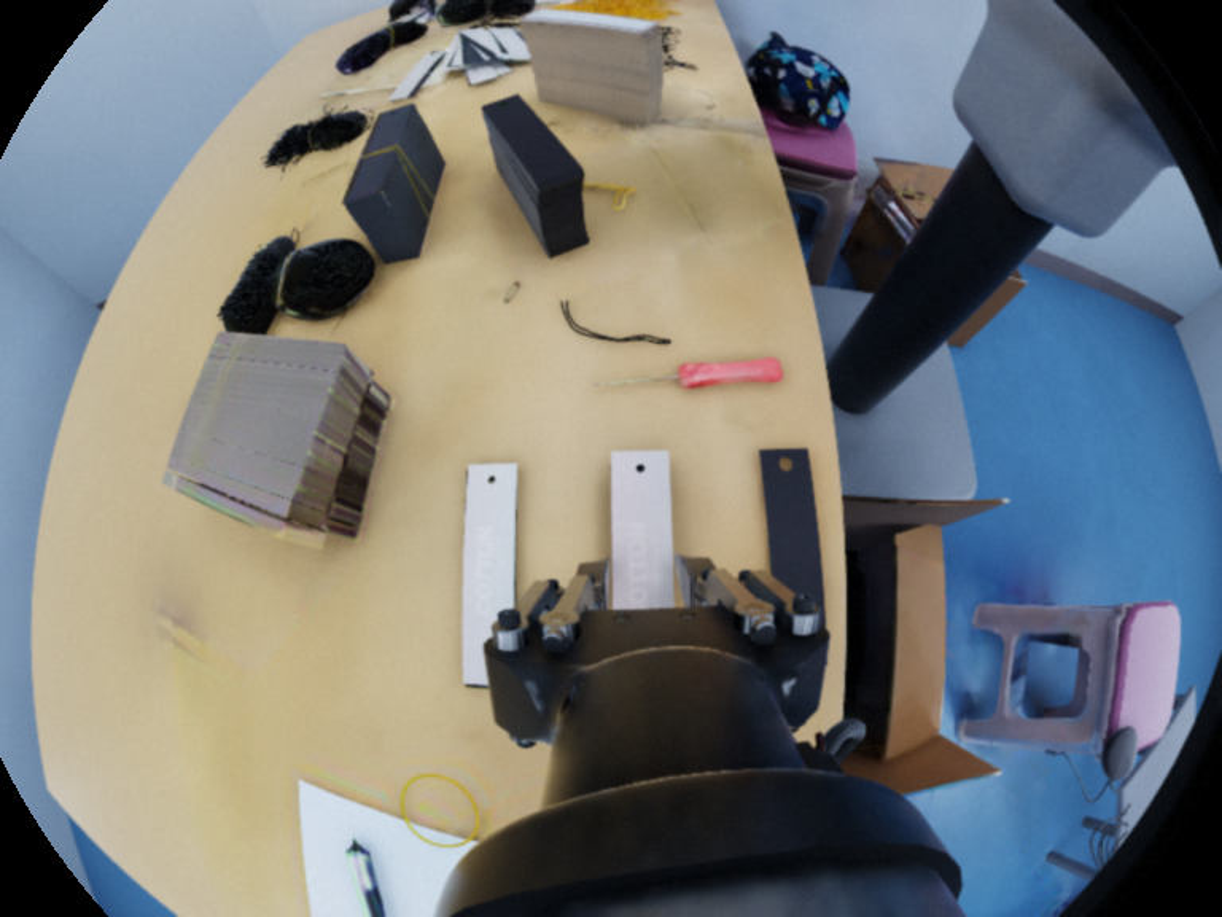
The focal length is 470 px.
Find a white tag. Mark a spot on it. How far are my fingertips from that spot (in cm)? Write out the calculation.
Where the fingertips would meet: pixel (641, 560), depth ≈ 22.9 cm
White tag: pixel (637, 556), depth ≈ 22.6 cm
Ahead = object depth - fingertip depth = 22.6 - 22.9 = -0.3 cm
Right of the fingertips ≈ -0.3 cm
Down from the fingertips ≈ -0.3 cm
Total distance = √(ahead² + right² + down²) = √((-0.3)² + (-0.3)² + (-0.3)²) = 0.5 cm
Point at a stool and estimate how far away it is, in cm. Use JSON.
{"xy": [1098, 647], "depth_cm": 48.4}
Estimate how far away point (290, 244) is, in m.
0.335
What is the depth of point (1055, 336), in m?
1.118
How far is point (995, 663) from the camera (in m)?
0.841
